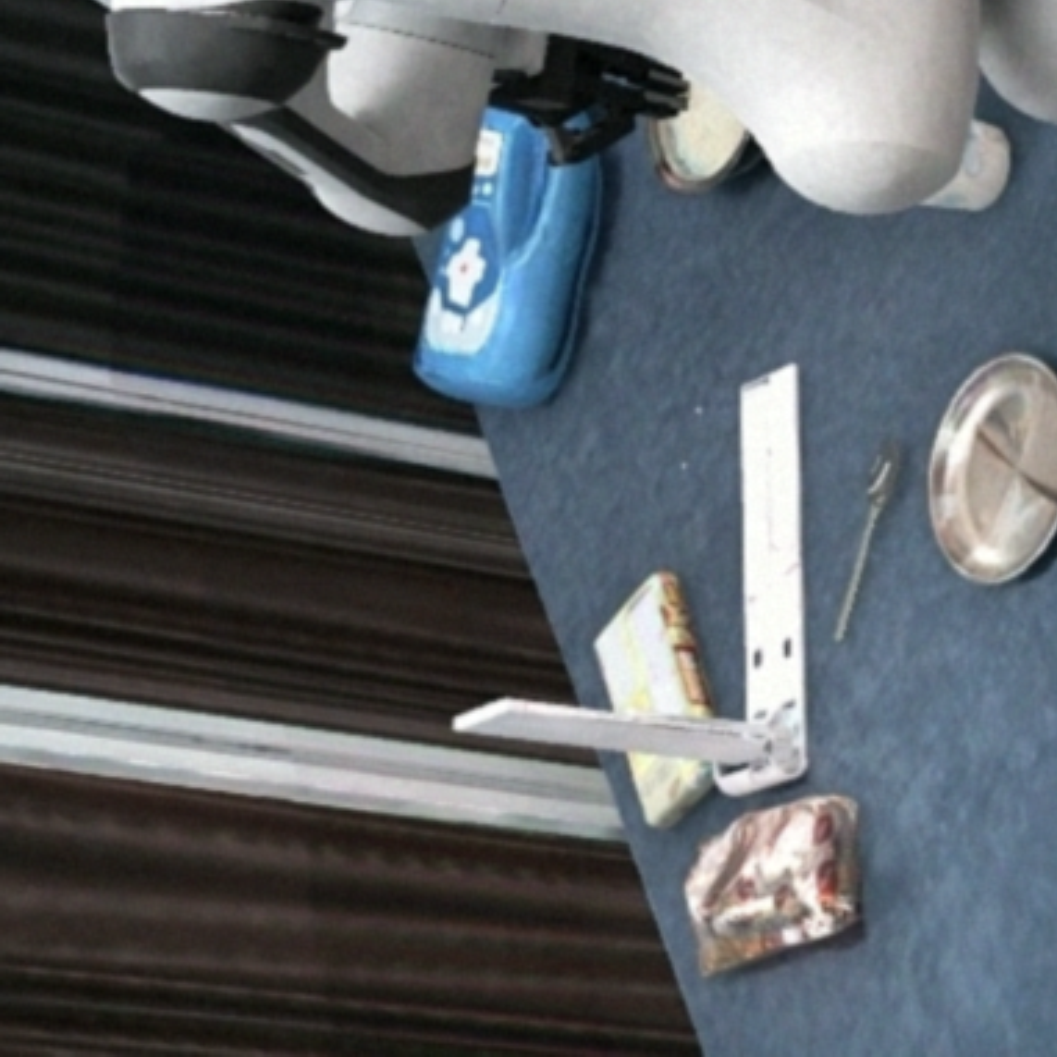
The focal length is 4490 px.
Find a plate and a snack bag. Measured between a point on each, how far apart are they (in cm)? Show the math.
Plate: pixel (1022, 453), depth: about 267.7 cm
Snack bag: pixel (744, 875), depth: about 276.9 cm
Gap across the image: about 30.9 cm
Depth gap = 276.9 - 267.7 = 9.2 cm
Distance = sqrt(gap across the image^2 + depth gap^2) = sqrt(30.9^2 + 9.2^2) = 32.2 cm
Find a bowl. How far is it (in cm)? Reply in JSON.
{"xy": [661, 145], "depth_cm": 297.7}
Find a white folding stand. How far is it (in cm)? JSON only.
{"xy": [622, 731], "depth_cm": 274.0}
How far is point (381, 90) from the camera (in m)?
2.589
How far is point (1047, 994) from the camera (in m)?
2.583
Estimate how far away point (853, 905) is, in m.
2.729
